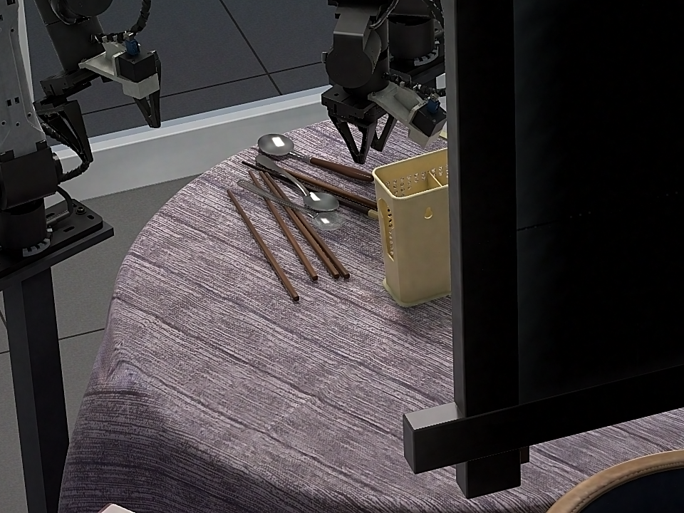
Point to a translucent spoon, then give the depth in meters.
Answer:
(323, 219), 4.373 meters

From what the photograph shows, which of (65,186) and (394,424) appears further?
(65,186)

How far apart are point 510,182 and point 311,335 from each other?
129.8 cm

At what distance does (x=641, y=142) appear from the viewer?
2932 millimetres

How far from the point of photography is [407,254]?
4.18m

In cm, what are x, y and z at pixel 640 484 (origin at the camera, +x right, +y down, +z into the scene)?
(30.8, 23.6, 372.2)

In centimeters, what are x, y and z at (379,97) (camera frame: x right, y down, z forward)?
(4.5, -18.9, 431.0)

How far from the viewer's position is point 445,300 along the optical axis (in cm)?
423.0

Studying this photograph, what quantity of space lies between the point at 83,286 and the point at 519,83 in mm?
2822

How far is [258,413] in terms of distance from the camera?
4.07 m

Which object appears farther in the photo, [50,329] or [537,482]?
[50,329]

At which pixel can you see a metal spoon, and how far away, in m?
[283,145], 4.513 m

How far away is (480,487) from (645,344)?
0.19 meters

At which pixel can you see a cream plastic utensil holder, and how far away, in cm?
(422,241), 417.8 cm

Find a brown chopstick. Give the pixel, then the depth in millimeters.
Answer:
(340, 268), 4280 millimeters

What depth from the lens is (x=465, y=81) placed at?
2.84 meters

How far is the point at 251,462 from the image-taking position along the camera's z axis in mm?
3992

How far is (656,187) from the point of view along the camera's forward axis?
296.2cm

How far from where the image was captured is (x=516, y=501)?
392.1cm

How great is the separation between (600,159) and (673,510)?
0.90 meters

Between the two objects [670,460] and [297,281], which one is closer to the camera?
[670,460]
